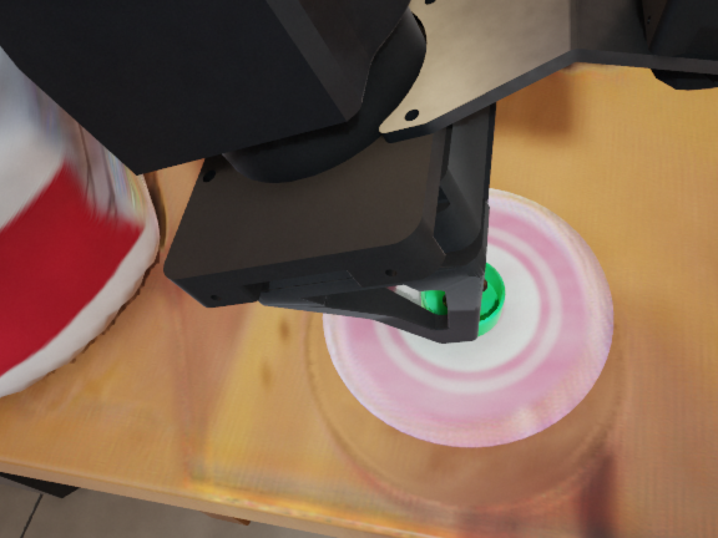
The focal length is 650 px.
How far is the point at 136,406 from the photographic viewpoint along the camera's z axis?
237 millimetres

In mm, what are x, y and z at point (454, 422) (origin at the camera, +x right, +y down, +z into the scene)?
(32, 52, 218)

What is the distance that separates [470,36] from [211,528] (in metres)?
0.93

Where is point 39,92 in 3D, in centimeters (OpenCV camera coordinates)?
(-8.6, -4.8, 18.2)

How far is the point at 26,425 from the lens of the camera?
23.8 centimetres

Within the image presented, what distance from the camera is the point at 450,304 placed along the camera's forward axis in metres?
0.18

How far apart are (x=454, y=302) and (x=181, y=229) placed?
2.97 inches

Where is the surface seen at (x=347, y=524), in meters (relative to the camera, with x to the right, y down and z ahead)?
(-0.004, 0.082, 0.209)

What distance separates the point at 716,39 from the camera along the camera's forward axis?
11.7cm

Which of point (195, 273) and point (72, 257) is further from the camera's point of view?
point (72, 257)

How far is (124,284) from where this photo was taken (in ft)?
0.80

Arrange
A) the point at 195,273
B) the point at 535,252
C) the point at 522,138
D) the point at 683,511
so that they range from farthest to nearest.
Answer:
the point at 522,138
the point at 535,252
the point at 683,511
the point at 195,273

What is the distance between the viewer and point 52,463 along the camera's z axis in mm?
230

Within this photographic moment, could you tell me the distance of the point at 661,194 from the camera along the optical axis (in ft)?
0.84

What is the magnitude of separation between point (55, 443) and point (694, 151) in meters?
0.27

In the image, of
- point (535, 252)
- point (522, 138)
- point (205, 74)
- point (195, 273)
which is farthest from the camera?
point (522, 138)

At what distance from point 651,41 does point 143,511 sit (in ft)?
3.28

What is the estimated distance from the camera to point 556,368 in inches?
8.78

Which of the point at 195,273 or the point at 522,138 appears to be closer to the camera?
the point at 195,273

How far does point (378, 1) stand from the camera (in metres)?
0.12

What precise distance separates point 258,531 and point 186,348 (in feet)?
2.52

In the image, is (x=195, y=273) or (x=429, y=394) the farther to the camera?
(x=429, y=394)

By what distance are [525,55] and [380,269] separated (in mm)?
52
